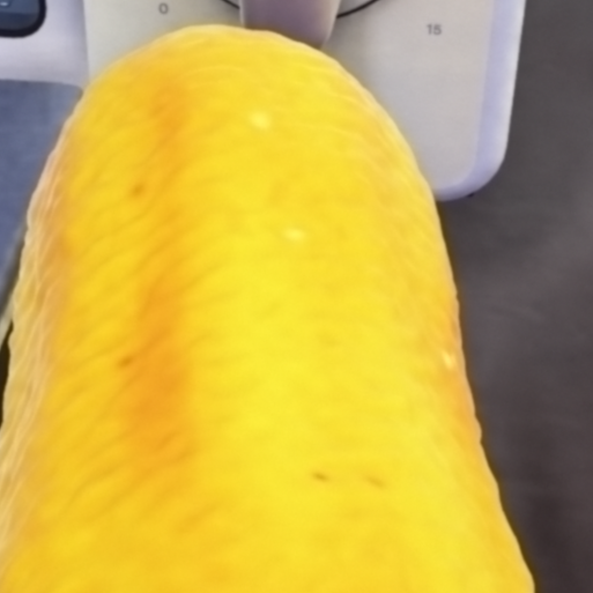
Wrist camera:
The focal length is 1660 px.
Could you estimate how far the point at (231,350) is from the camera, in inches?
5.1 in

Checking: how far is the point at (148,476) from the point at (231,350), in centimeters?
1.6 cm

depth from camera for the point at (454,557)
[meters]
0.118 m

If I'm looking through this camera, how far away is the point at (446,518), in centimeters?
12.1 cm

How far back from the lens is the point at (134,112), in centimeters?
16.3 cm

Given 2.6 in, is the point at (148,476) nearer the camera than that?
no

